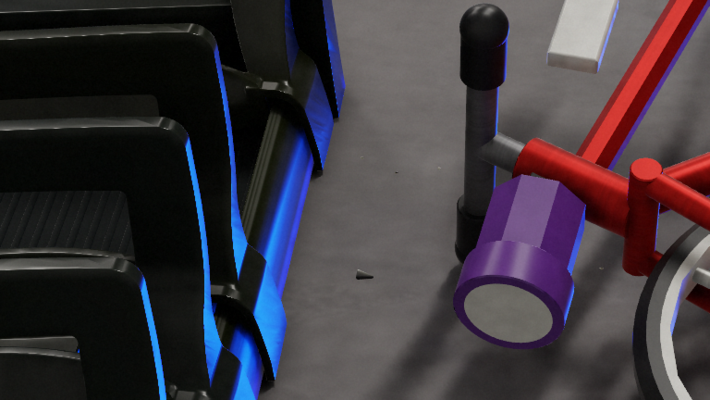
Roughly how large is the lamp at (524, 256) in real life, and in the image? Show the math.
Real size ≈ 3.7 cm
Edge pixels: (499, 346), (546, 178)
Size in pixels = √((546 - 499)² + (346 - 178)²) = 174 px
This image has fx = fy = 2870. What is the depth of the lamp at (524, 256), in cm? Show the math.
Depth = focal length × real size / size in pixels = 2870 × 3.7 / 174 = 61.0 cm
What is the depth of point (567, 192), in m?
0.61
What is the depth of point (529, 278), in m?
0.59
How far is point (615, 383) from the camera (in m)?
0.62
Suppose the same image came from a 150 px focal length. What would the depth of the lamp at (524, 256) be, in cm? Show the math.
Depth = focal length × real size / size in pixels = 150 × 3.7 / 174 = 3.2 cm
